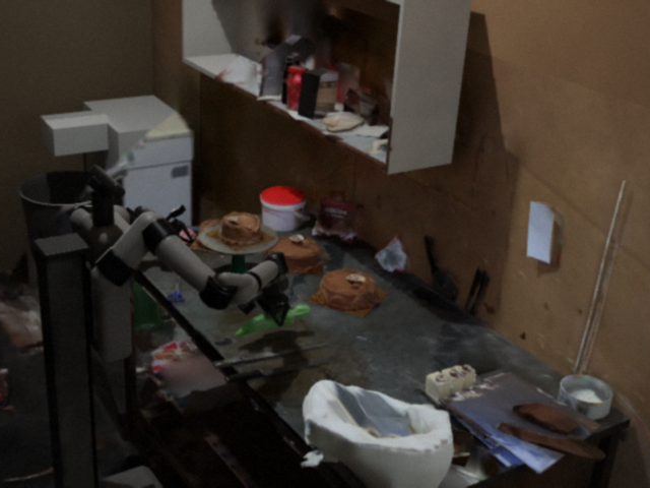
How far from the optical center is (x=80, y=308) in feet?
8.391

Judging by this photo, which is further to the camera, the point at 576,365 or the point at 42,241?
the point at 576,365

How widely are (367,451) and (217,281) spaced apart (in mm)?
610

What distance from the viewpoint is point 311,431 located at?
2143mm

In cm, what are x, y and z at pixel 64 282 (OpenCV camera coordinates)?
(-72.0, 10.5, 249.7)

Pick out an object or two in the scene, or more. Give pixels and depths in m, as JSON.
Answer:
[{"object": "cake stand", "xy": [236, 262], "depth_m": 3.102}, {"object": "white sack", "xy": [393, 454], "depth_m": 2.064}, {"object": "dark grey box", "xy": [320, 80], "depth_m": 3.153}, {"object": "green icing bag", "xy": [256, 323], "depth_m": 2.754}]

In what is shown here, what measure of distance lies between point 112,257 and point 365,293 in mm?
928

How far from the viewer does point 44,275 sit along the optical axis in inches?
97.77

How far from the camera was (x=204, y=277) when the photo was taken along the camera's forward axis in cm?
237.1

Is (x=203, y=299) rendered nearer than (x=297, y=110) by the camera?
Yes

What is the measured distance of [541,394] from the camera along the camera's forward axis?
2565 mm

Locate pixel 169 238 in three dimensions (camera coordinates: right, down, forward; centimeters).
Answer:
(-41.4, -1.5, 240.2)

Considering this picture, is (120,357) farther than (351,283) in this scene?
No

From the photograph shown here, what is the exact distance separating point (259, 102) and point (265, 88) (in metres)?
0.055

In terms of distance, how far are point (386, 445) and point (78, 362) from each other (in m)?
1.027

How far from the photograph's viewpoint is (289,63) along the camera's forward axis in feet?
10.831

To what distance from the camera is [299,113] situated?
3249mm

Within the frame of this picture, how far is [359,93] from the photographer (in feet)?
10.615
